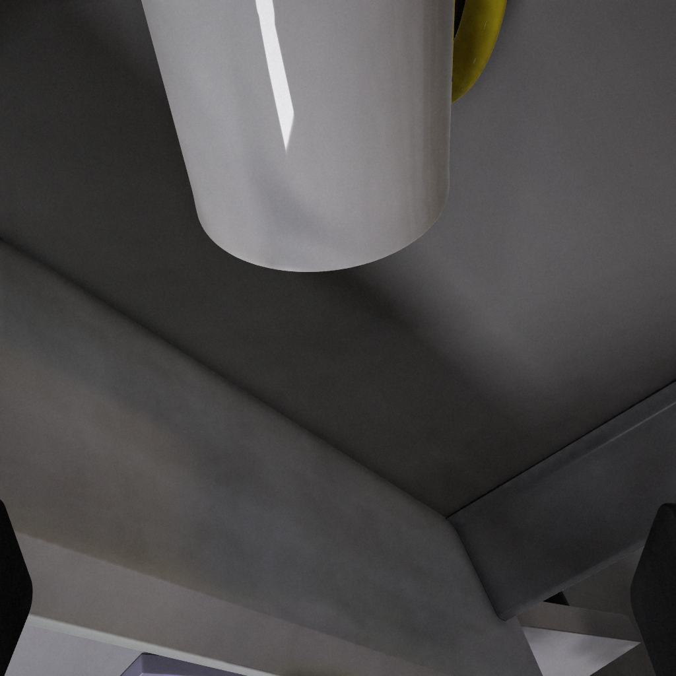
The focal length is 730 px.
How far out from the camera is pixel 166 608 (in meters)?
0.230

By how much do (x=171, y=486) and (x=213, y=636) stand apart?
0.173ft

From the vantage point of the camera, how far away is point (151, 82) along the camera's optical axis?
24.0cm

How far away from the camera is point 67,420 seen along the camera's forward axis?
9.26 inches

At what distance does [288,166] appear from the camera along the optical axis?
7.26 inches

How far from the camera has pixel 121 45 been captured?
22.9cm

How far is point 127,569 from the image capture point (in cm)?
21.8

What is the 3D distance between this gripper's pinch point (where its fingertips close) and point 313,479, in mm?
257

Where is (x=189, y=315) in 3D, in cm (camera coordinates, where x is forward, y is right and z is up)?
(31.4, -6.4, 1.0)

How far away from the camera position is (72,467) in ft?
0.736

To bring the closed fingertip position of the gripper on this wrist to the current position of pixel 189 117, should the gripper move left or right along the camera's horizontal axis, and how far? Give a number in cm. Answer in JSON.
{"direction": "left", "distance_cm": 3.7}

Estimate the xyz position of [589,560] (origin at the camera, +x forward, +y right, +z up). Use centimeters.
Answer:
(44.9, 15.5, -13.7)

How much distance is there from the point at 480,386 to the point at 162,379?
184mm

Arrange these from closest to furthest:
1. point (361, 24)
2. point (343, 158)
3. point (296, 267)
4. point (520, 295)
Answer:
point (361, 24) → point (343, 158) → point (296, 267) → point (520, 295)

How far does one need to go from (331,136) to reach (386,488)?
296mm

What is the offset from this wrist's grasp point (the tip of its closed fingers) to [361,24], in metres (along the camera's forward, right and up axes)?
(0.052, 0.006, 0.090)

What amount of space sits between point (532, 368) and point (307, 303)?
0.486 ft

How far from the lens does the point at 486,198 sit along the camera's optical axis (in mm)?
311

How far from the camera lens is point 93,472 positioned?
0.231 meters

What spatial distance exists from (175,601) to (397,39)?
17.8cm

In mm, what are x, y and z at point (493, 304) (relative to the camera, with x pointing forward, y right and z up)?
(360, 77, 16)

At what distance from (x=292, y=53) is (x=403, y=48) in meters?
0.027

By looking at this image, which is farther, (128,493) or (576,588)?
(576,588)

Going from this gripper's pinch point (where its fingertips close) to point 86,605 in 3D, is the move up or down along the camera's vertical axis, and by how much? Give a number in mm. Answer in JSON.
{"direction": "down", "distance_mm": 55}

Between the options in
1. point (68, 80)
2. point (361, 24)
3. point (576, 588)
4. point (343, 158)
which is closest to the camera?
point (361, 24)

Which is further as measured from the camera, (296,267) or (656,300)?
(656,300)

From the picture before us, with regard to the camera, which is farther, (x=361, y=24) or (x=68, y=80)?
(x=68, y=80)
